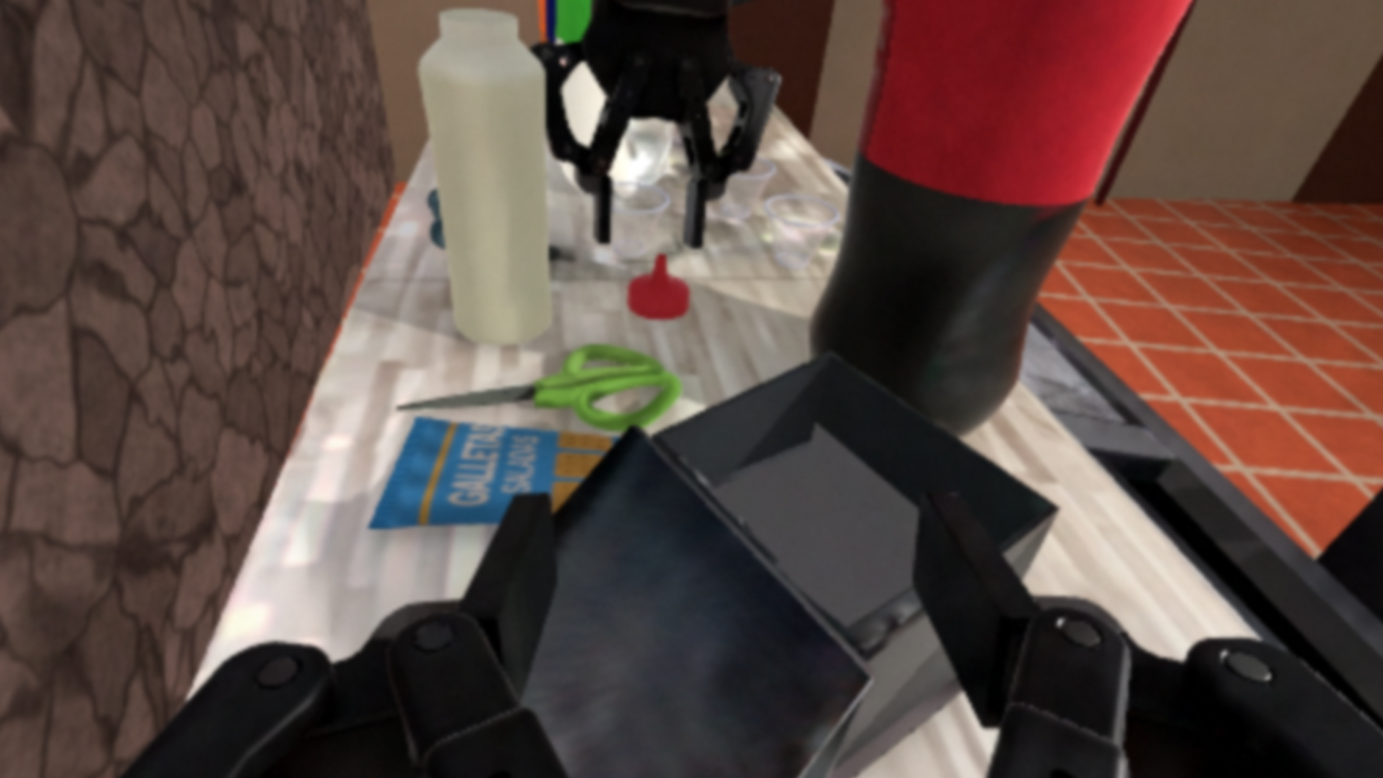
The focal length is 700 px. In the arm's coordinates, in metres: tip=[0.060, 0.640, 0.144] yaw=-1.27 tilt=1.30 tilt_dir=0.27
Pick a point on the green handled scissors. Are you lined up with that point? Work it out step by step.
Green handled scissors: at (569, 390)
Where the gripper would land, going straight down: (706, 664)
Error right in the picture ≈ -0.062 m
Error up in the picture ≈ 0.172 m
Picture right, in the arm's axes = (cos(yaw), sin(yaw)) = (cos(-1.27), sin(-1.27)) = (0.296, -0.955)
Picture up, in the arm's axes = (-sin(yaw), cos(yaw)) = (0.955, 0.296)
Move = error right · picture right + error up · picture up = -0.062 · (0.296, -0.955) + 0.172 · (0.955, 0.296) = (0.146, 0.110) m
Goal = tip + move = (0.060, 0.640) + (0.146, 0.110) = (0.206, 0.750) m
Length of the move = √(0.146² + 0.110²) = 0.183 m
Lined up (within 0.02 m)? 0.183 ≥ 0.02, so no
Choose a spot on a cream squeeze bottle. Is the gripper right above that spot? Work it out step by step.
Cream squeeze bottle: at (510, 278)
Where the gripper would land, going straight down: (706, 664)
Error right in the picture ≈ -0.098 m
Error up in the picture ≈ 0.221 m
Picture right, in the arm's axes = (cos(yaw), sin(yaw)) = (cos(-1.27), sin(-1.27)) = (0.296, -0.955)
Picture up, in the arm's axes = (-sin(yaw), cos(yaw)) = (0.955, 0.296)
Move = error right · picture right + error up · picture up = -0.098 · (0.296, -0.955) + 0.221 · (0.955, 0.296) = (0.182, 0.159) m
Goal = tip + move = (0.060, 0.640) + (0.182, 0.159) = (0.242, 0.799) m
Length of the move = √(0.182² + 0.159²) = 0.242 m
Lined up (within 0.02 m)? 0.242 ≥ 0.02, so no
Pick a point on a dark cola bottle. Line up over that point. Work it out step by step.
Dark cola bottle: at (1054, 43)
Where the gripper would land, going straight down: (706, 664)
Error right in the picture ≈ 0.101 m
Error up in the picture ≈ 0.144 m
Picture right, in the arm's axes = (cos(yaw), sin(yaw)) = (cos(-1.27), sin(-1.27)) = (0.296, -0.955)
Picture up, in the arm's axes = (-sin(yaw), cos(yaw)) = (0.955, 0.296)
Move = error right · picture right + error up · picture up = 0.101 · (0.296, -0.955) + 0.144 · (0.955, 0.296) = (0.167, -0.054) m
Goal = tip + move = (0.060, 0.640) + (0.167, -0.054) = (0.227, 0.586) m
Length of the move = √(0.167² + (-0.054)²) = 0.176 m
Already lined up (within 0.02 m)? 0.176 ≥ 0.02, so no
